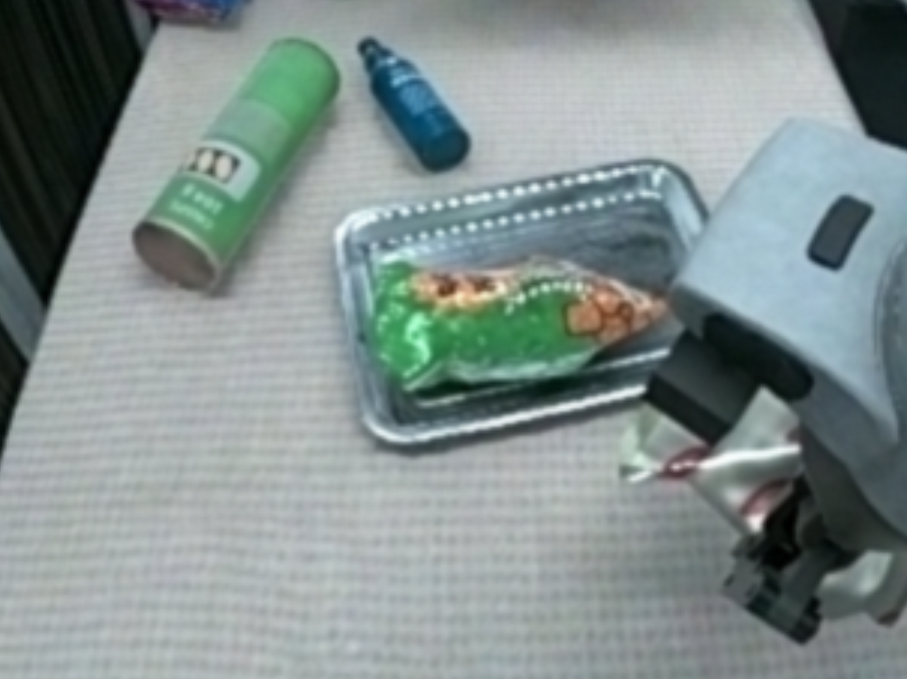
To fit around the green cylindrical can at <286, 82>, the fingers should spread 2.5 in.
The camera is separated from the green cylindrical can at <286, 82> by 26.8 in.
